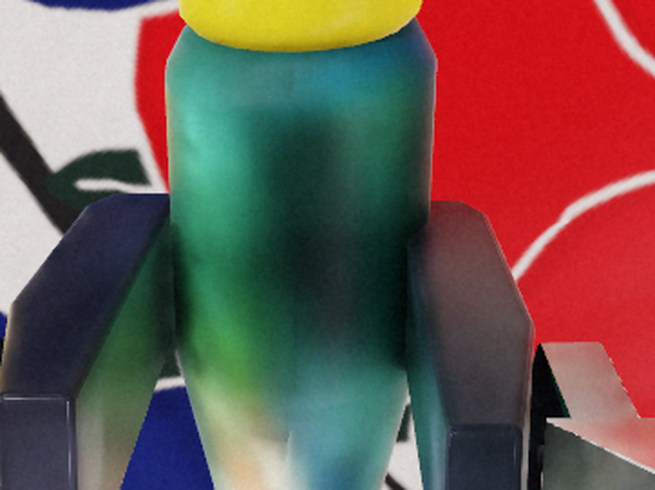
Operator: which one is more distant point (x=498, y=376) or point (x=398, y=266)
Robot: Point (x=398, y=266), it's more distant.
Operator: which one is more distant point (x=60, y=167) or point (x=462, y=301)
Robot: Point (x=60, y=167), it's more distant.
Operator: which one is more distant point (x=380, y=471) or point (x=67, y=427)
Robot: Point (x=380, y=471), it's more distant.
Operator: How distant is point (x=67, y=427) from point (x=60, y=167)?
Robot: About 199 mm.
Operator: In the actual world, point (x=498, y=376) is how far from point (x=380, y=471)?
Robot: Around 52 mm, point to point.
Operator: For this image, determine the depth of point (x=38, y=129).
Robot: 271 mm from the camera.
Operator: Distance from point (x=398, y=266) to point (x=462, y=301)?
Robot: The distance is about 19 mm.
